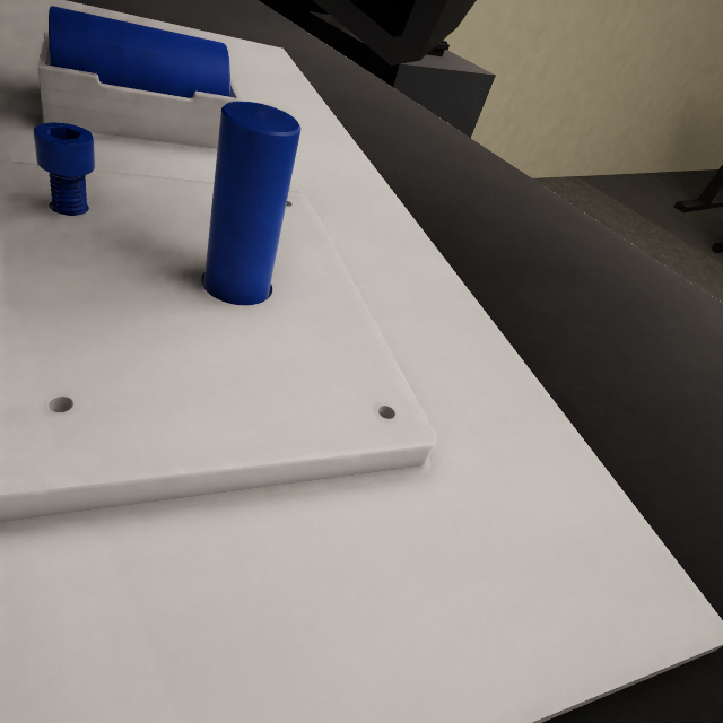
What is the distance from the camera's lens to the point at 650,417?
0.543 ft

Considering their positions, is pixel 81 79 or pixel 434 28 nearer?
pixel 434 28

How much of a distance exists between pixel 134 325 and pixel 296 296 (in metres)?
0.040

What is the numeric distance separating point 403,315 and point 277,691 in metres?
0.105

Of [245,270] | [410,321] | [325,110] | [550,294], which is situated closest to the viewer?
[245,270]

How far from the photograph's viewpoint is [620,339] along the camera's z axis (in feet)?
0.648

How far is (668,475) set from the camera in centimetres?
14.7

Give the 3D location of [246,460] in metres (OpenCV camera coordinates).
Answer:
(-0.020, 0.018, 0.095)

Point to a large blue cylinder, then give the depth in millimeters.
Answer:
[194, 66], 192 millimeters

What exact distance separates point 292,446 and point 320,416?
10mm

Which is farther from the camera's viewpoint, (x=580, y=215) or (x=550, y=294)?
(x=580, y=215)

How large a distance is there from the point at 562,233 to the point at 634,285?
0.044 meters

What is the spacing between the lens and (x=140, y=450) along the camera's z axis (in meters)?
0.091

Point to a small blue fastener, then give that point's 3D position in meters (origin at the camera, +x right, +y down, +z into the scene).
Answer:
[68, 159], at (-0.069, -0.047, 0.126)

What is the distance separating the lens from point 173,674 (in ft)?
0.247

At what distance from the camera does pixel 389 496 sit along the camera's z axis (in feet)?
0.356

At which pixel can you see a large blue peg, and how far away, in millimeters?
(242, 218), 114 millimeters

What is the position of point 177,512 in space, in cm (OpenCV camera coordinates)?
(-3.2, 2.6, 9.4)

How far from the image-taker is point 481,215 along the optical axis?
9.87 inches

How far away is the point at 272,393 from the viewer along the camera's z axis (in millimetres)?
109
